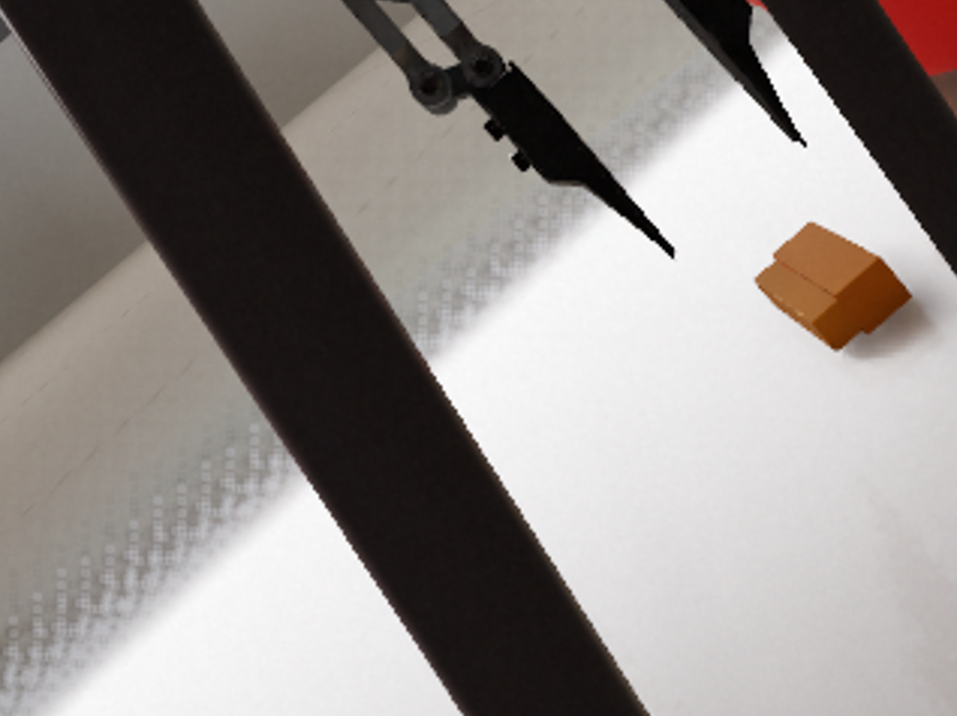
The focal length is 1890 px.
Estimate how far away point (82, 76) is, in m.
0.171
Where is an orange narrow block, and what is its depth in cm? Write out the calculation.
Position in the image: (817, 287)
Opposite edges: (794, 321), (866, 250)
Apparent size = sqrt((866 - 794)**2 + (321 - 250)**2) = 101 px
Actual size ~ 2.6 cm
Distance from the camera = focal length * actual size / apparent size = 1890 * 2.6 / 101 = 48.7 cm
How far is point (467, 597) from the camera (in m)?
0.183
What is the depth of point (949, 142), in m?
0.309
